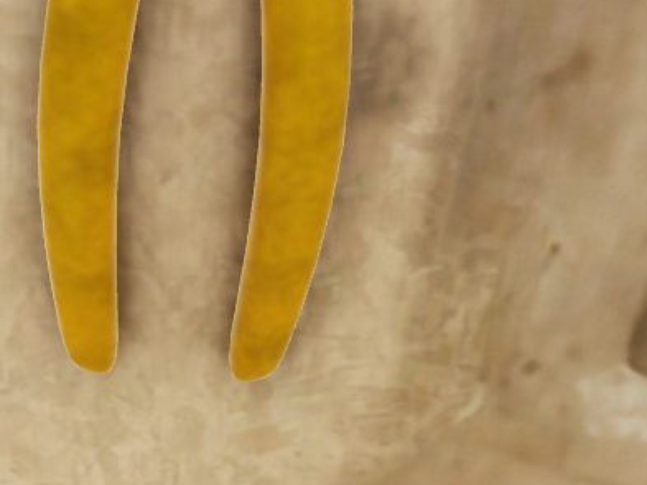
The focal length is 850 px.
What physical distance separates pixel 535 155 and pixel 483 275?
1.12 inches

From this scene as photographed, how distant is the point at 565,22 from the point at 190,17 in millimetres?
70

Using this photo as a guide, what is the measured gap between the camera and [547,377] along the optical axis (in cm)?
20.8

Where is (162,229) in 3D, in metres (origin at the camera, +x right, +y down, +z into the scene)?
(-0.034, -0.003, 0.175)

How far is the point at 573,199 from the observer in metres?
0.187

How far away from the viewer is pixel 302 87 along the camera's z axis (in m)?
0.147

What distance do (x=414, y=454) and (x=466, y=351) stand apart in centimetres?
3.2

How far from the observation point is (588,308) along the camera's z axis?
0.658 feet

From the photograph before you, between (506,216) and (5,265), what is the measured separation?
10.6 centimetres

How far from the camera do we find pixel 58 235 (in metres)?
0.155

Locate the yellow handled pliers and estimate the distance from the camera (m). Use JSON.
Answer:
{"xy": [297, 43], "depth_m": 0.143}

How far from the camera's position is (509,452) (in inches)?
8.58

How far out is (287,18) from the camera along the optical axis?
0.141m

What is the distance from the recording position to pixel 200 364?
7.58 inches

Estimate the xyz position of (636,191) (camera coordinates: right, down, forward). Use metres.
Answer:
(0.062, -0.011, 0.188)
